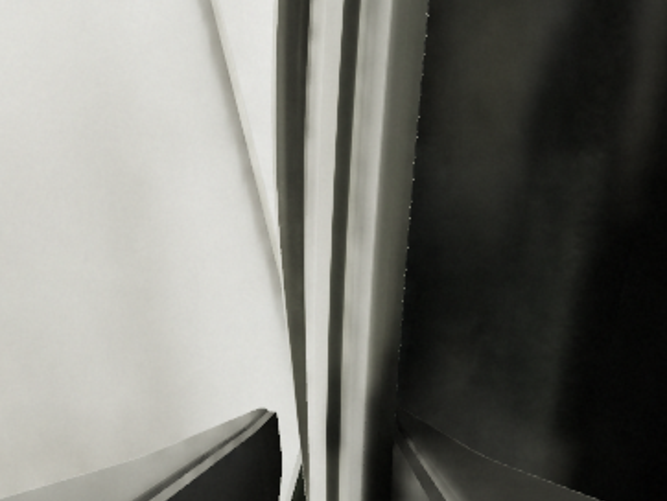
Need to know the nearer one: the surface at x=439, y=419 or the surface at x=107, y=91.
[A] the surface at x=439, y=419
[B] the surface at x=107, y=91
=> [A] the surface at x=439, y=419
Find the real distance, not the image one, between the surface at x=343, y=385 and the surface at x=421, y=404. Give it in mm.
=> 14 mm
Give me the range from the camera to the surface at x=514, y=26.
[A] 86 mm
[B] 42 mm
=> [A] 86 mm
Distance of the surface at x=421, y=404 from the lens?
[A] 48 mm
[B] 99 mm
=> [B] 99 mm
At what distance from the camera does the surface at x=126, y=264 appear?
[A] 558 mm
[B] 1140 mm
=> [A] 558 mm
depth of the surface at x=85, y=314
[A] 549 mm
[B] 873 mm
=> [A] 549 mm
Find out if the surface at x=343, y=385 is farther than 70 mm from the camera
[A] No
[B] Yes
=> [B] Yes
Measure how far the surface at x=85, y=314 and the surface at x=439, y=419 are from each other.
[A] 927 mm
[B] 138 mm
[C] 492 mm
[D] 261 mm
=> [C] 492 mm
